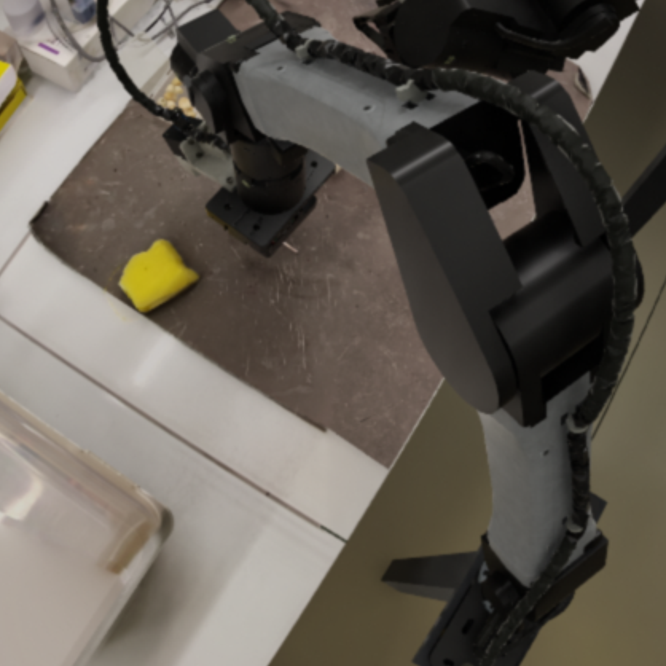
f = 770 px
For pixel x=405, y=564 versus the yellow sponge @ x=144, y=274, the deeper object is pixel x=405, y=564.
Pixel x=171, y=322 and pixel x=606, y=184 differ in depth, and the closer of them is pixel x=606, y=184.
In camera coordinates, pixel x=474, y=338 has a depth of 30.7 cm.
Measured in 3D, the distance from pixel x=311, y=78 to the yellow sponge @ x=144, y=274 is 34.6 cm.
